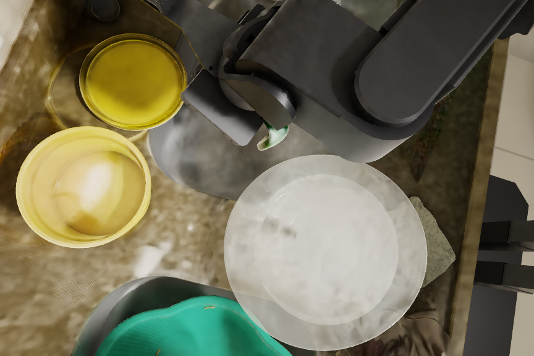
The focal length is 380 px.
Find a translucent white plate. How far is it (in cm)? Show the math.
Position in the image: (317, 287)
Edges: (234, 296), (413, 207)
Size in the image = sqrt((413 - 234)^2 + (296 - 207)^2) = 200 px
Real size ≈ 22.9 cm
Distance = focal length * real size / size in the image = 380 * 22.9 / 200 = 43.5 cm
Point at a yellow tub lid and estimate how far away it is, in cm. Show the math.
Position in the image: (109, 83)
Edges: (122, 129), (143, 34)
Size in the image = sqrt((143 - 122)^2 + (129 - 34)^2) = 97 px
Real size ≈ 11.8 cm
Distance = focal length * real size / size in the image = 380 * 11.8 / 97 = 46.2 cm
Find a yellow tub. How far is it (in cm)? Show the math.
Position in the image: (73, 193)
Edges: (83, 126), (83, 247)
Size in the image = 247 - 126 = 121 px
Real size ≈ 11.3 cm
Distance = focal length * real size / size in the image = 380 * 11.3 / 121 = 35.5 cm
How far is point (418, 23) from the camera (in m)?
0.210
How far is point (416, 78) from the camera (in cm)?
20.4
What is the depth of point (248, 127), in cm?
31.5
